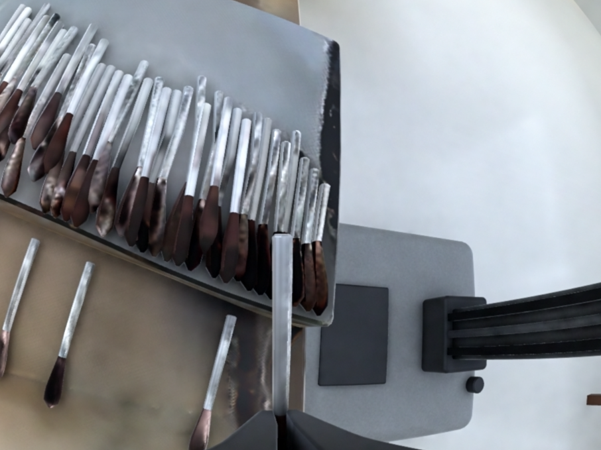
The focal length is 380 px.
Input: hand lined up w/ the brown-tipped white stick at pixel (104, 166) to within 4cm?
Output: no
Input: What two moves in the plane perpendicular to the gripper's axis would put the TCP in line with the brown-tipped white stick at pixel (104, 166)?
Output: 5.4cm left, 6.4cm up
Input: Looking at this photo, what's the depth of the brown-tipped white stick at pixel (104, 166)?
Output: about 11.5cm
